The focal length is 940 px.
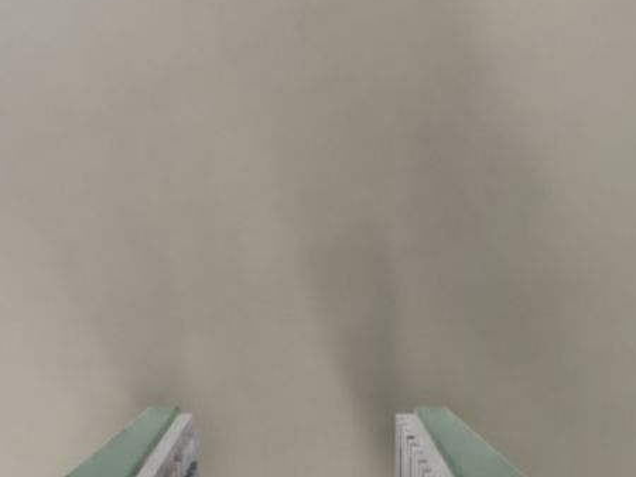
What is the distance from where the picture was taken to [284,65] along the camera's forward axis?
0.168m

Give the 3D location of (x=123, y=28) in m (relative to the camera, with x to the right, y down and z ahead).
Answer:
(-0.035, -0.037, 0.167)

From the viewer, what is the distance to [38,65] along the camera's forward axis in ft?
0.549

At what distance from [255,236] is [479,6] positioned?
0.058 m

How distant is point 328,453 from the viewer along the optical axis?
0.171 m

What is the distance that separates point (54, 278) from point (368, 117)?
2.51 inches

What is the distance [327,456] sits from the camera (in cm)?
17.1

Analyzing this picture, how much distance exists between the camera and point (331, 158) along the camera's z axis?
0.169 m

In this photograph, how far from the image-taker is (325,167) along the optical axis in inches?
6.66

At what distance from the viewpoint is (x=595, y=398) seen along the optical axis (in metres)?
0.172

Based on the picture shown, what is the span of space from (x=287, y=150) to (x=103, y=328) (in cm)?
4.6

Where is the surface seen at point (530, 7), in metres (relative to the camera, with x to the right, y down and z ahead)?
(0.038, -0.041, 0.169)

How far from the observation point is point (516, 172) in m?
0.170

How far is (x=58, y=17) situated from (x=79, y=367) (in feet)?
0.207

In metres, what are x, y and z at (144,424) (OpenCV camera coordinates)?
(-0.024, 0.026, 0.128)

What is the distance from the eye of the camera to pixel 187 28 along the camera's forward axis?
0.550 feet

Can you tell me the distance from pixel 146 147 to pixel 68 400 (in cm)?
4.8
